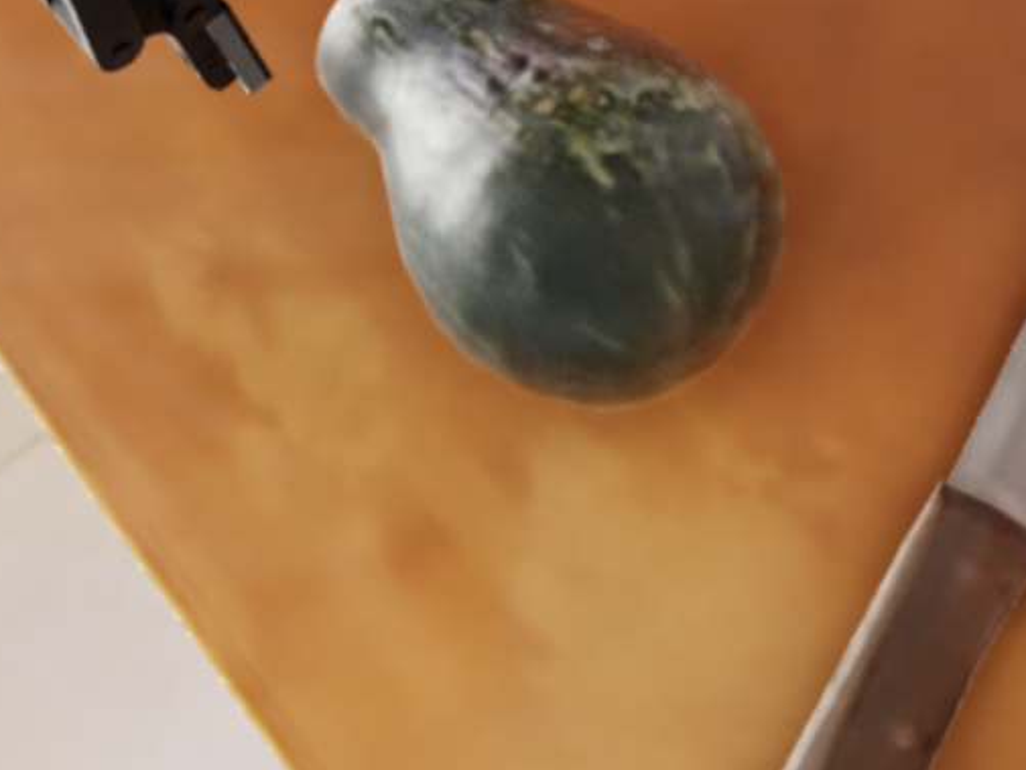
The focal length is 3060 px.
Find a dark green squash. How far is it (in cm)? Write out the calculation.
Location: (624, 226)
Edge pixels: (324, 24), (748, 328)
Span in the image = √((748 − 324)² + (328 − 24)²) = 522 px
Actual span ≈ 13.4 cm
Depth = focal length × actual span ÷ span in the image = 3060 × 13.4 ÷ 522 = 78.6 cm
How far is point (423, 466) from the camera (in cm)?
81.4
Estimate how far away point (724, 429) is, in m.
0.814
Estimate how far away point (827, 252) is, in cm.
82.2
